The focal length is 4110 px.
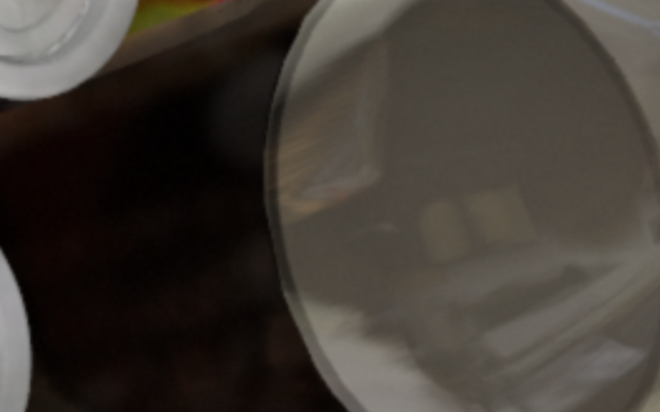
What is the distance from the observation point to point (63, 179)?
500mm

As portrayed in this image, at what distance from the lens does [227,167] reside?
47.4 cm

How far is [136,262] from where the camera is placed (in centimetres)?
48.6

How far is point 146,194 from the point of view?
48.5cm

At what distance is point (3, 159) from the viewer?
1.686ft

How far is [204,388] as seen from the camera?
48.3 cm

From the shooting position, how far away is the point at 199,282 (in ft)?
1.57
